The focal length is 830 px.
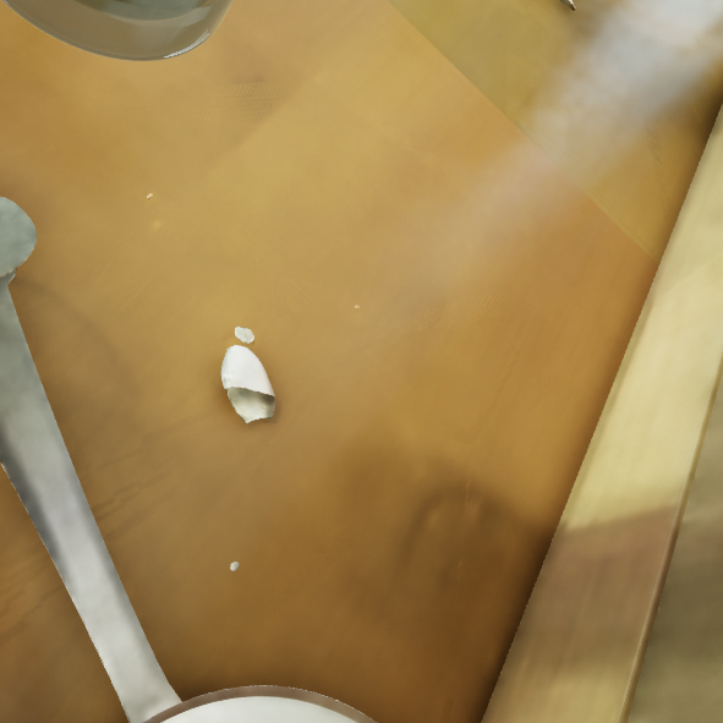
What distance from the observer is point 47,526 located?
140mm

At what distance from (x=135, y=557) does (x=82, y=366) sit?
0.046 m

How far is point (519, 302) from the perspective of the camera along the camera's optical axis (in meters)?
0.282

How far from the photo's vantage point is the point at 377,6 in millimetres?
306

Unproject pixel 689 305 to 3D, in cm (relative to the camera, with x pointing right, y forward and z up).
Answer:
(11.3, 28.6, 1.9)

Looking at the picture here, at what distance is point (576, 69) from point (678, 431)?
0.633 feet

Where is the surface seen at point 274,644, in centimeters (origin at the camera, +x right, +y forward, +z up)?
(-2.0, 19.2, -6.5)

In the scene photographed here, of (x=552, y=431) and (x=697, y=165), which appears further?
(x=697, y=165)

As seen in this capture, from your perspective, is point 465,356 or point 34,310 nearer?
point 34,310

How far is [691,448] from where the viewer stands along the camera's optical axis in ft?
0.741

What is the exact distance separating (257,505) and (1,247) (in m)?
0.085

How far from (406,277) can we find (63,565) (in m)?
0.150

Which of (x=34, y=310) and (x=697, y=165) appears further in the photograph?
(x=697, y=165)

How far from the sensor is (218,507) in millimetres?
198

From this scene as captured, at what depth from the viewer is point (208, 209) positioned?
231 mm

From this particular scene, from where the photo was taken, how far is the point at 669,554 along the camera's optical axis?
203mm

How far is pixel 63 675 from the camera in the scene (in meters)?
0.167
